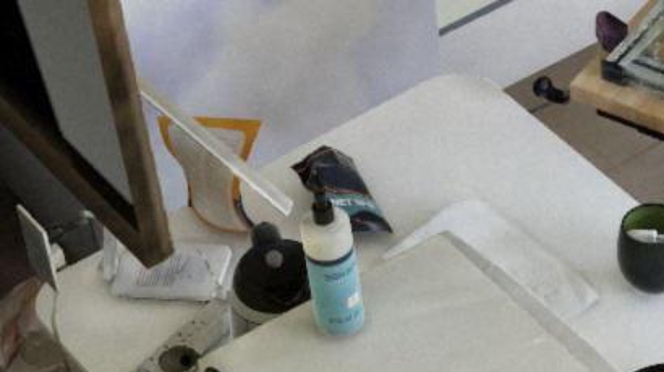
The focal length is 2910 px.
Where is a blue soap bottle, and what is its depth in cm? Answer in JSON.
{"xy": [336, 249], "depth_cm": 353.2}
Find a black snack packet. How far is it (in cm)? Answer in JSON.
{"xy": [329, 164], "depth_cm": 424.2}
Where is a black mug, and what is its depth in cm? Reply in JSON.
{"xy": [651, 277], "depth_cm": 405.2}
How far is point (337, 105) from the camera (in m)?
5.240
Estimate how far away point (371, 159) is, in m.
4.343
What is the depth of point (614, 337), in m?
4.056
